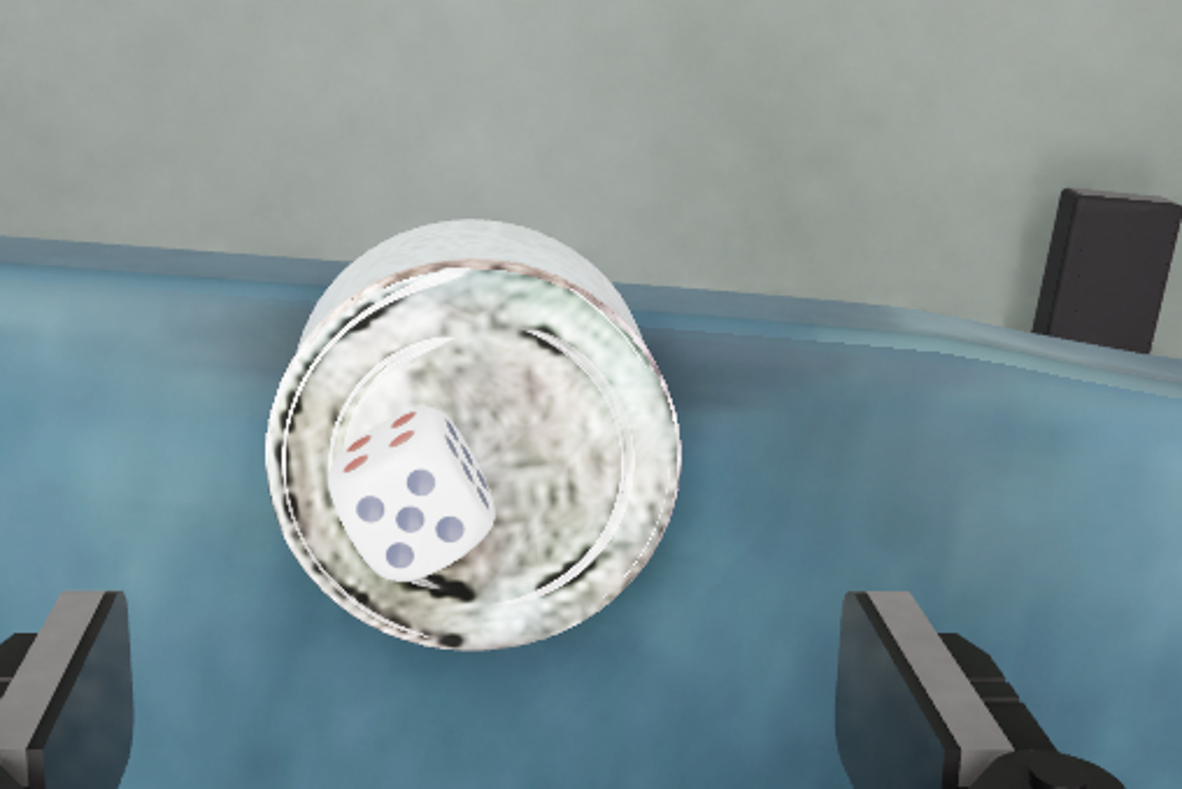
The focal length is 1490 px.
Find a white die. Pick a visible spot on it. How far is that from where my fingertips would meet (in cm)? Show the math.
Where the fingertips would meet: at (483, 638), depth: about 18.6 cm
White die: at (419, 478), depth: about 19.6 cm
Ahead = object depth - fingertip depth = 19.6 - 18.6 = 1.0 cm
Right of the fingertips: about -0.8 cm
Down from the fingertips: about -1.9 cm
Straight-line distance = sqrt(ahead^2 + right^2 + down^2) = sqrt(1.0^2 + (-0.8)^2 + (-1.9)^2) = 2.3 cm
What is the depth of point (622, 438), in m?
0.213
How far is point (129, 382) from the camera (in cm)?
24.7
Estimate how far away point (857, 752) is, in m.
0.172
